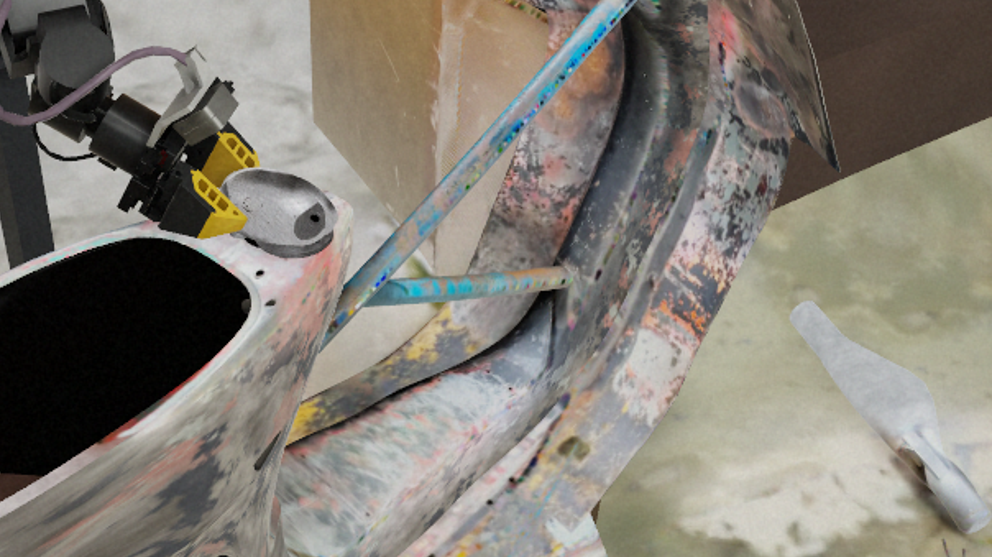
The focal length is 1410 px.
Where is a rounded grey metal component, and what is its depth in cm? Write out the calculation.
Location: (288, 227)
Endpoints: (264, 251), (289, 174)
Apparent size = sqrt((289 - 264)**2 + (251 - 174)**2) = 81 px
Physical size ~ 7.1 cm
Depth = focal length * physical size / apparent size = 1410 * 7.1 / 81 = 123.6 cm
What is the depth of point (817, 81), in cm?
138.1
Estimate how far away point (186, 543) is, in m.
1.169
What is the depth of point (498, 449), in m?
1.685
